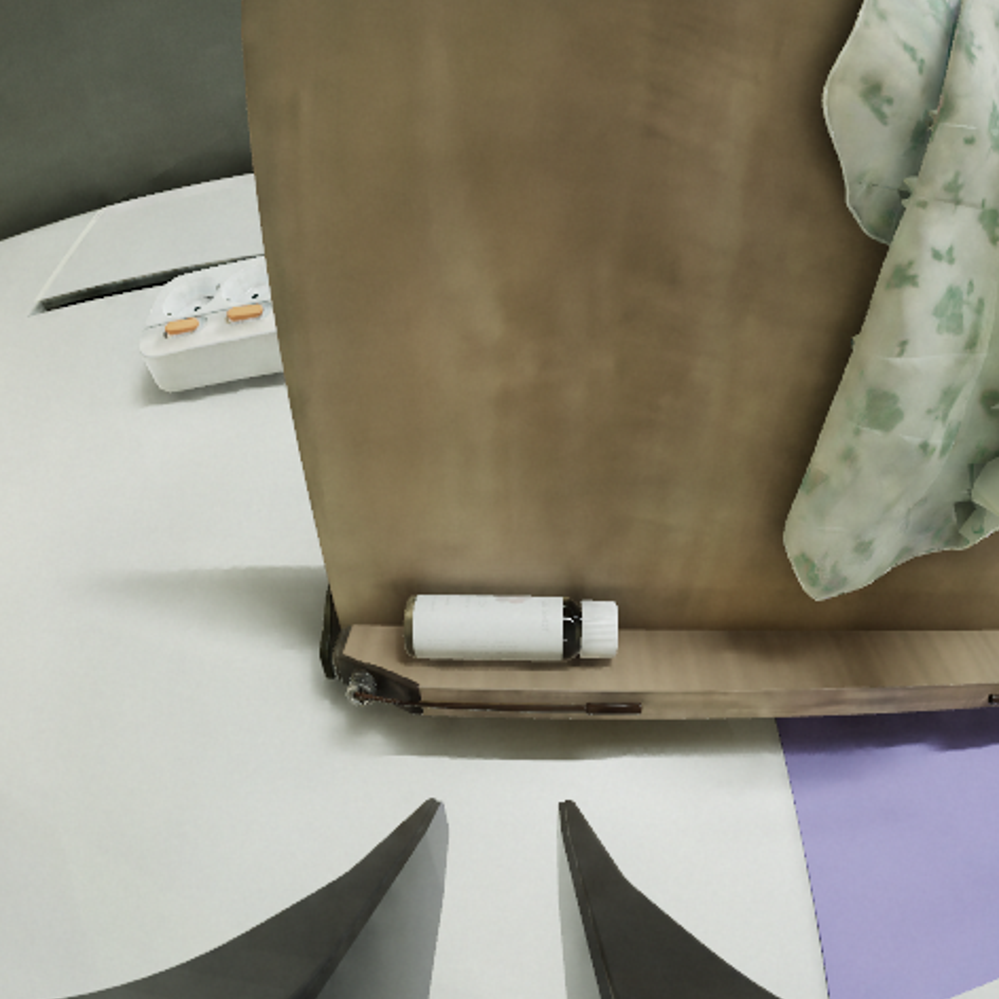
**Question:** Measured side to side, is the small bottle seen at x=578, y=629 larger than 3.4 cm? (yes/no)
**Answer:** No

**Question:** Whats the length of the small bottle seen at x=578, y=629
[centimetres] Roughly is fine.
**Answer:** About 8 cm

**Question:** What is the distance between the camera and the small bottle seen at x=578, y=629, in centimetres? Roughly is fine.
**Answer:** About 24 cm

